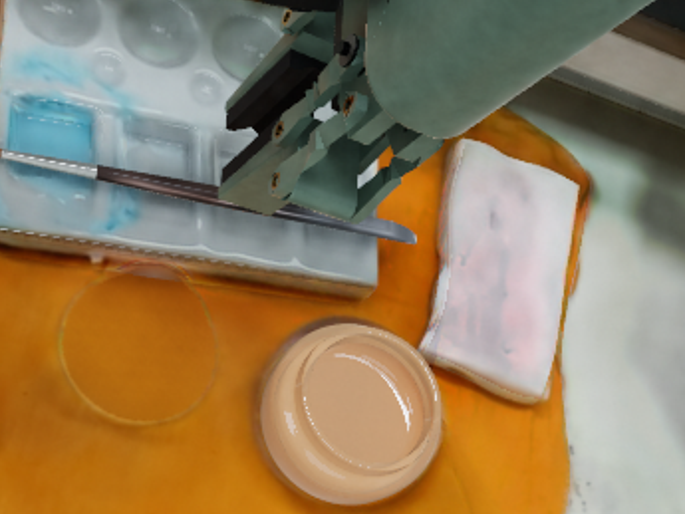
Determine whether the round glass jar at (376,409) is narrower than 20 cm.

Yep.

